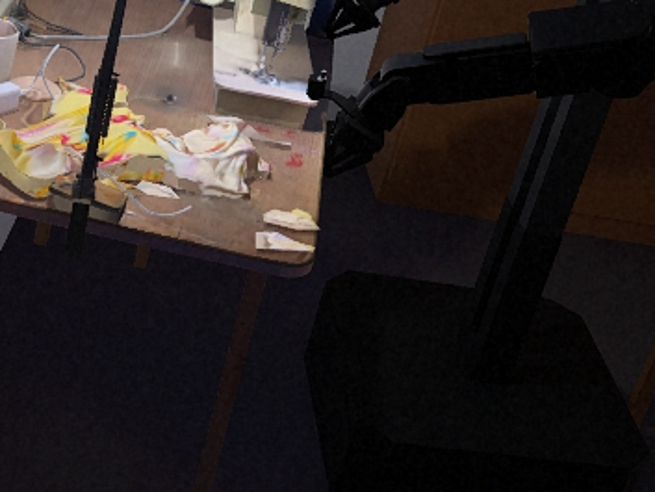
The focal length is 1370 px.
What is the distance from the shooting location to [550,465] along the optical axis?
259.6 cm

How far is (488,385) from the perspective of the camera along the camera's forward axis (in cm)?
276.1

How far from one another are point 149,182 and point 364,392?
2.441ft

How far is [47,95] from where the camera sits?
7.384 feet

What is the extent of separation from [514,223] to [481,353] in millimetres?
268

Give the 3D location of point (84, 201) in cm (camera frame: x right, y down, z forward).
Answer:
(-34.4, -6.3, 195.6)

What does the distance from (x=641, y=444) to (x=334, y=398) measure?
617 mm

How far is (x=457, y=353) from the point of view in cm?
283.7

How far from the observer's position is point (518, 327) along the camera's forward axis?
2.707 metres

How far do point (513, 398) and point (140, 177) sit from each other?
3.313ft

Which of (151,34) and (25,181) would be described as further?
(151,34)

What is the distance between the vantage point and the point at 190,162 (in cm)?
209.9

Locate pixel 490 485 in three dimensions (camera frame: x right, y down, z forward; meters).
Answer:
(0.312, 0.457, 2.603)

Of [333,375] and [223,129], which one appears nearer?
[223,129]

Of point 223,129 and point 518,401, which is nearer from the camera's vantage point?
point 223,129

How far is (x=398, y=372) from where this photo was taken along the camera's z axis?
2.722 meters

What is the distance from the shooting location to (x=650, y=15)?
1881 mm
